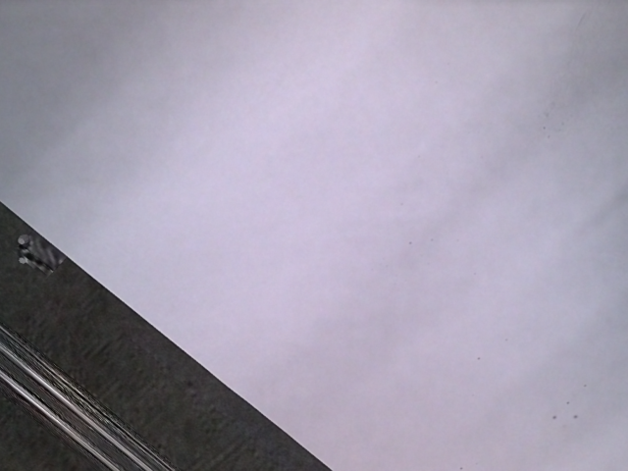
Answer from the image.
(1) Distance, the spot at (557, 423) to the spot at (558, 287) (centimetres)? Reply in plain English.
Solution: It's about 7 cm.
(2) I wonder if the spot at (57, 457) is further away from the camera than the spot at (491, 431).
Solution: yep
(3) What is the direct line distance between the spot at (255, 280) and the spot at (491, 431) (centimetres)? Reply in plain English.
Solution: Looks like 14 cm.
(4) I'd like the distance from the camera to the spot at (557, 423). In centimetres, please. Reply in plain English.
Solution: I'd say 33 cm.
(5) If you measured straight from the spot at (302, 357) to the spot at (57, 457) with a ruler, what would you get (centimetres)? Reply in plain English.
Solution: About 100 cm apart.
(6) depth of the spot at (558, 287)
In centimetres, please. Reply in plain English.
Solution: It's 30 cm away.
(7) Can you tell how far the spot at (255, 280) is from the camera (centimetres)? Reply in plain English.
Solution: Around 31 cm.
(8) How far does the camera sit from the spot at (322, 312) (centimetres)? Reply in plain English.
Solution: About 31 cm from the camera.
